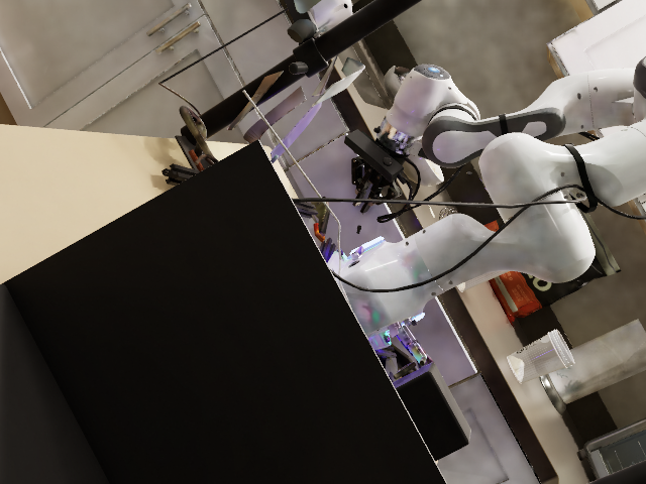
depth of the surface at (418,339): 5.5 ft.
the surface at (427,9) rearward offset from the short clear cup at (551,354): 1.7 ft.
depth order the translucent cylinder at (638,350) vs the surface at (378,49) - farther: The surface at (378,49).
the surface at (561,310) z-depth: 7.3 ft.
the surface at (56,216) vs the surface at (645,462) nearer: The surface at (56,216).
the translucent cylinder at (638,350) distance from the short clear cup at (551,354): 1.3 ft.
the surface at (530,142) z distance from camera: 3.9 ft.
